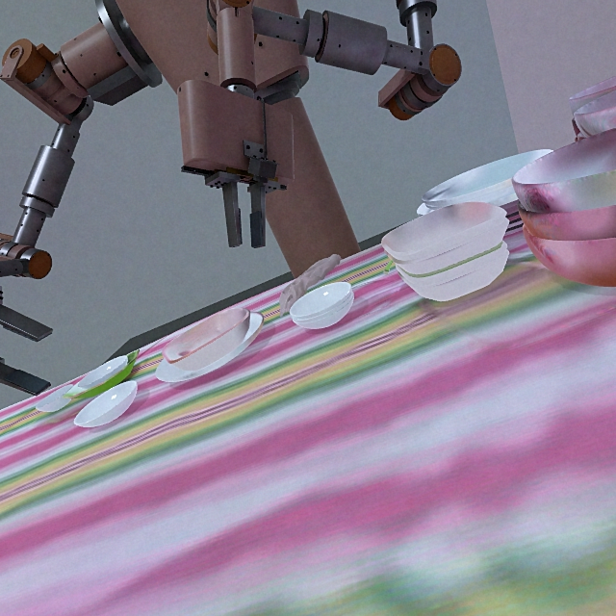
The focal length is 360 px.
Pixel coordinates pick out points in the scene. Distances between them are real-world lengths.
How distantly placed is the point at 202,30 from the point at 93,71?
0.845ft

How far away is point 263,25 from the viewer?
0.470 meters

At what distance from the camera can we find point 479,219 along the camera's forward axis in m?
0.356

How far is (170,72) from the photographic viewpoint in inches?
26.40

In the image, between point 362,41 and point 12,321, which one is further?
point 362,41

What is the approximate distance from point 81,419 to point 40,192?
1.867 feet

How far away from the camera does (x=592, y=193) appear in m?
0.219

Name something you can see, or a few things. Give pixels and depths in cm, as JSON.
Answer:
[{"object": "small white dish", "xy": [319, 298], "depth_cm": 45.3}, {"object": "green dish", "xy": [108, 385], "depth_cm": 53.3}]

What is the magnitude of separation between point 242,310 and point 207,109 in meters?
0.241

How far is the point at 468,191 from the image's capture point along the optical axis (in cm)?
50.6

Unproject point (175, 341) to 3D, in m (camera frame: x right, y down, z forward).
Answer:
(-0.182, 0.046, 0.498)

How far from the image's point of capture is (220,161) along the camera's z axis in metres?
0.399

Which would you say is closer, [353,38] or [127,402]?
[127,402]

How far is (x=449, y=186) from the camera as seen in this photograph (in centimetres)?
52.8

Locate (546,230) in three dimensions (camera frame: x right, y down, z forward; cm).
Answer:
(16.9, -5.5, 25.6)

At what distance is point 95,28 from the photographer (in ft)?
2.278

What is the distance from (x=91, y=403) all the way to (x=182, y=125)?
0.358 meters

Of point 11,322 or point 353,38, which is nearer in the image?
point 11,322
